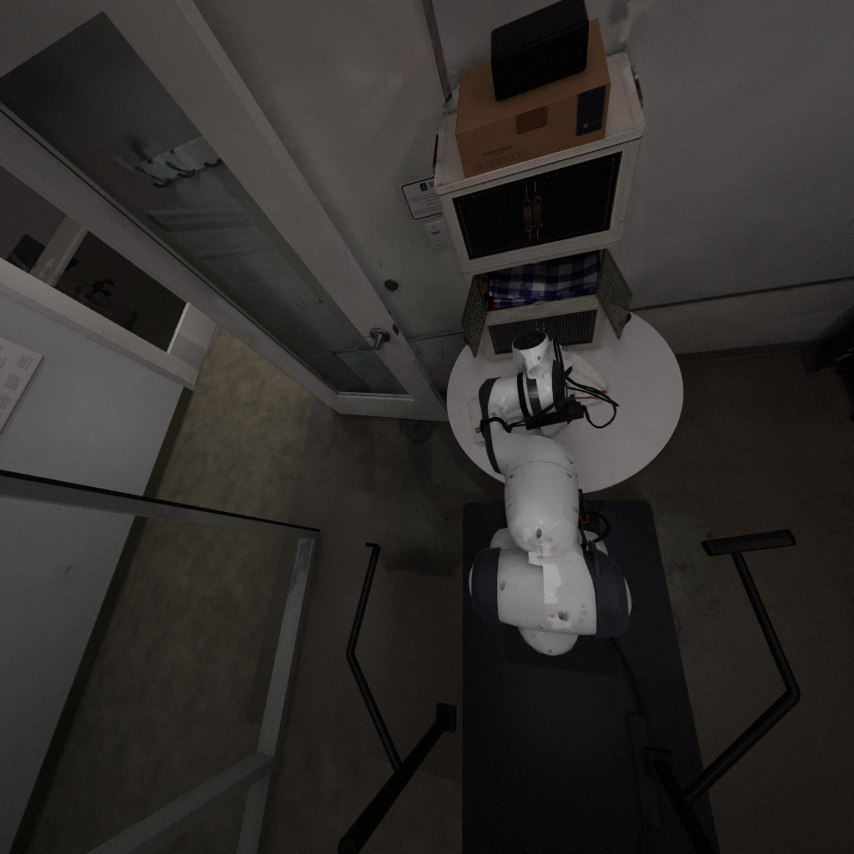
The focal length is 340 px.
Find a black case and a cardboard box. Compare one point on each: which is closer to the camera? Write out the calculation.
Black case: at (528, 50), depth ≈ 67.1 cm
Cardboard box: at (488, 135), depth ≈ 75.6 cm
Compare the depths: 67.1 < 75.6
Answer: black case
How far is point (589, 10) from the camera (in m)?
0.779
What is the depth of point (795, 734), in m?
1.361
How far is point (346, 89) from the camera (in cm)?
95.2
